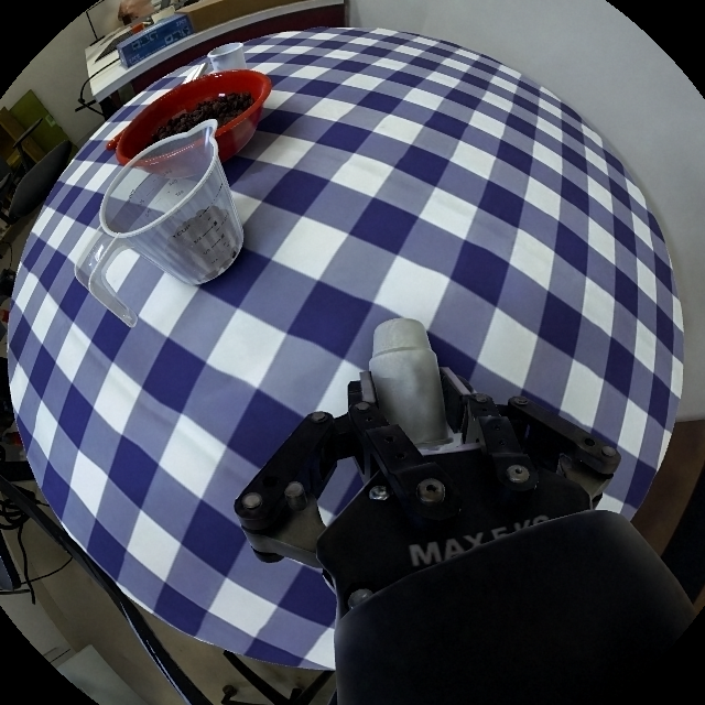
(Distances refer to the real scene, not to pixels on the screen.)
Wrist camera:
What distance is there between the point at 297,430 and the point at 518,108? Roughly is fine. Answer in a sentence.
The distance is about 47 cm.
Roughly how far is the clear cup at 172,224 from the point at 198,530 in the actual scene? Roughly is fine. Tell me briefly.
approx 19 cm
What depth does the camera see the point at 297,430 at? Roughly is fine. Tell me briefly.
Approximately 11 cm.
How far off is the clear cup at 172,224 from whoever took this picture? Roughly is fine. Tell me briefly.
Approximately 13 cm.
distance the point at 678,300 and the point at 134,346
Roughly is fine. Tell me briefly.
59 cm
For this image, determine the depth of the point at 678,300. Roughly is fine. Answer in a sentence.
It's about 21 cm away.
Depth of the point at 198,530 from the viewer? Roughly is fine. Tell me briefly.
Roughly 16 cm from the viewpoint.
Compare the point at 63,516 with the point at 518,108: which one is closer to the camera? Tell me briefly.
Looks like the point at 63,516.
